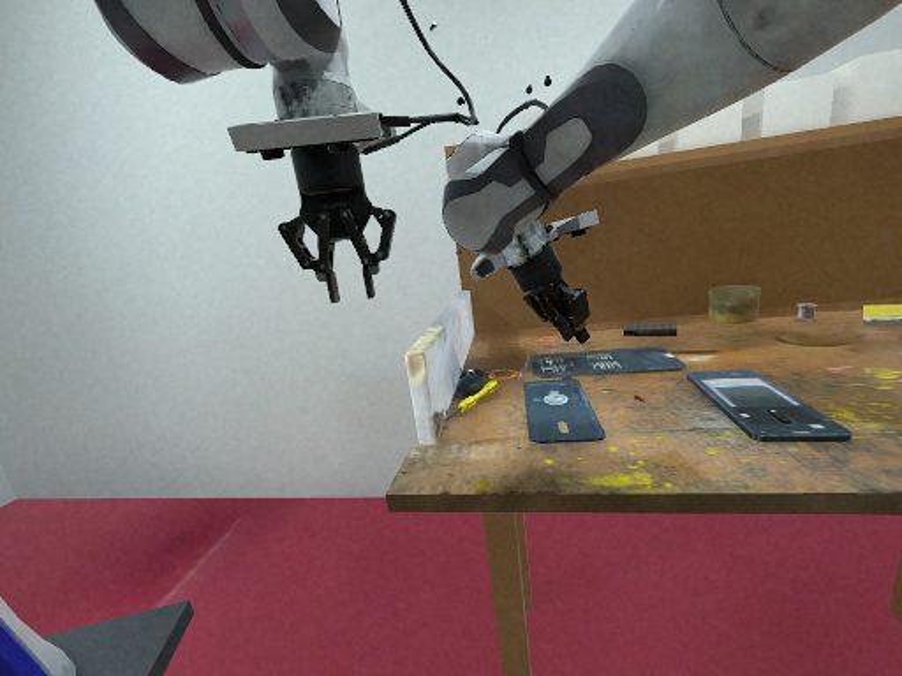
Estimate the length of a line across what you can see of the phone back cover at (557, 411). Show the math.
Real size ~ 7.9 cm
Opposite edges: (527, 413), (593, 409)
Size in the image = sqrt((593 - 527)**2 + (413 - 409)**2) = 66 px
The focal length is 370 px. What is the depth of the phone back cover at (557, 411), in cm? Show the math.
Depth = focal length * real size / size in the image = 370 * 7.9 / 66 = 44.3 cm
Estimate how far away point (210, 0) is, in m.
0.283
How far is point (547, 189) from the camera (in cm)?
32.6
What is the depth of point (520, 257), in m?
0.539
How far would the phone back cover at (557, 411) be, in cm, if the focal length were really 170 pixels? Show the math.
Depth = focal length * real size / size in the image = 170 * 7.9 / 66 = 20.3 cm
